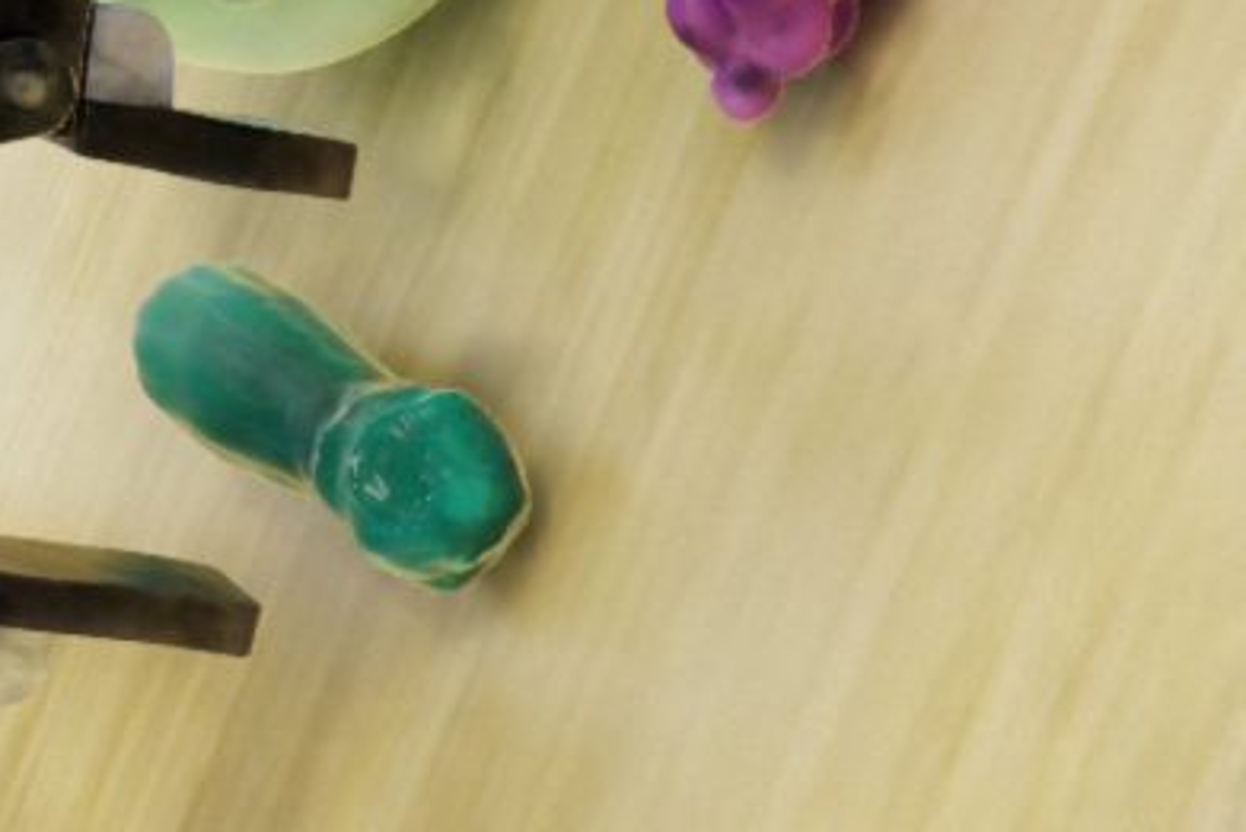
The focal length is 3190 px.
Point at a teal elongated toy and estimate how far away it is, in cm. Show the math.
Position in the image: (224, 329)
Edges: (282, 487), (372, 356)
Apparent size = sqrt((372 - 282)**2 + (487 - 356)**2) = 159 px
Physical size ~ 2.2 cm
Depth = focal length * physical size / apparent size = 3190 * 2.2 / 159 = 44.1 cm
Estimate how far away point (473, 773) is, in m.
0.389
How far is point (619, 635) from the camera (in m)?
0.370
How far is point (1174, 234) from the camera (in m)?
0.304
